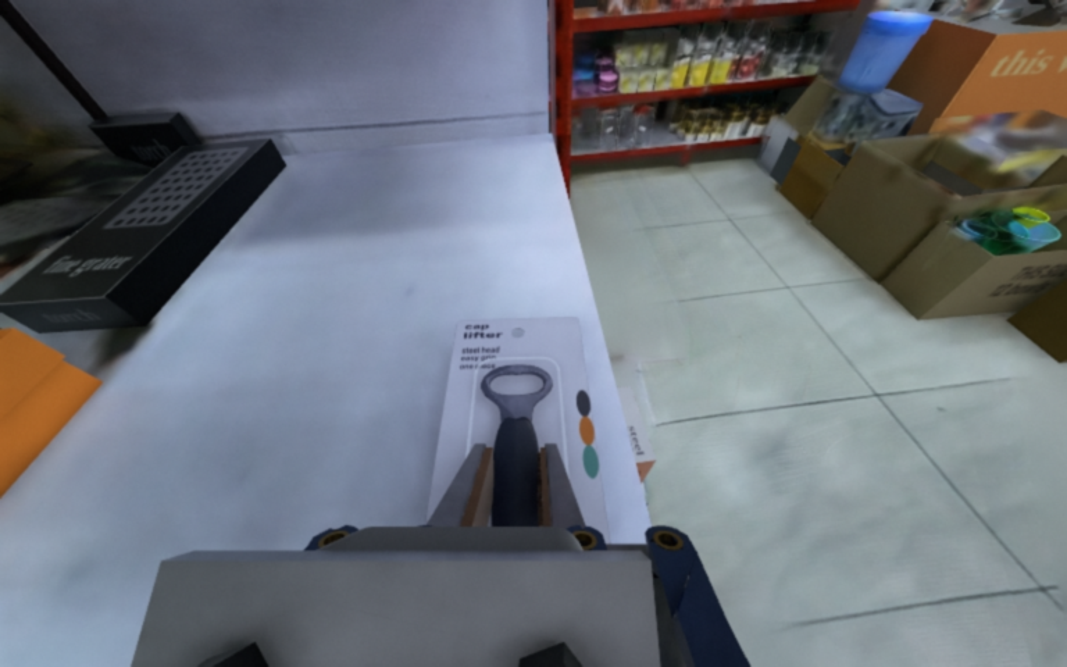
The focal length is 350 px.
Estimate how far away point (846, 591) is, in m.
0.888
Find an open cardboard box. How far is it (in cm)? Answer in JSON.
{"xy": [927, 213], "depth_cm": 134.4}
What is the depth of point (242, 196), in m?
0.356
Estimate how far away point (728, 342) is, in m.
1.392
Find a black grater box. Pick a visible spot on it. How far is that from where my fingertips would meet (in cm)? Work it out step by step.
Where the fingertips would meet: pixel (515, 474), depth ≈ 13.6 cm
Black grater box: pixel (96, 288), depth ≈ 24.3 cm
Ahead = object depth - fingertip depth = 24.3 - 13.6 = 10.7 cm
Right of the fingertips ≈ -29.4 cm
Down from the fingertips ≈ -8.5 cm
Distance = √(ahead² + right² + down²) = √(10.7² + (-29.4)² + (-8.5)²) = 32.4 cm
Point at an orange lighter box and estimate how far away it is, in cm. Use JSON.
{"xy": [20, 442], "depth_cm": 19.4}
